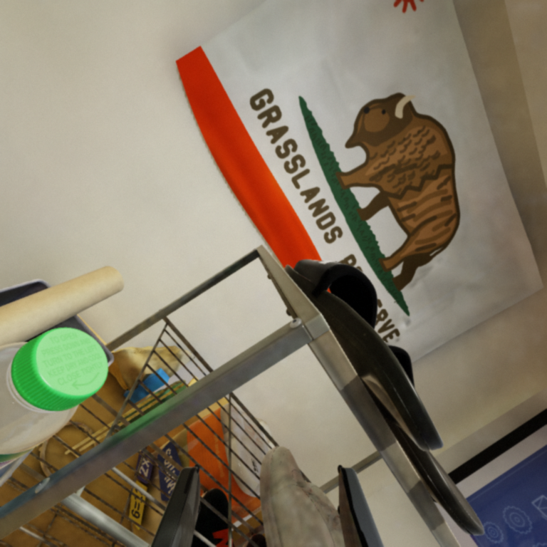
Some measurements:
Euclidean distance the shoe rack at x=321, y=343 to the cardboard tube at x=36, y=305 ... 321 millimeters.
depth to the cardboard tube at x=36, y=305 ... 276 millimeters.
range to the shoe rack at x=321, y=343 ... 158 millimeters.
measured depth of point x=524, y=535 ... 905 millimeters.
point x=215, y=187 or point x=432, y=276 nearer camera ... Point x=215, y=187.
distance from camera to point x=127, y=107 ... 709 millimeters.
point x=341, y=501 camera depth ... 97 millimeters.
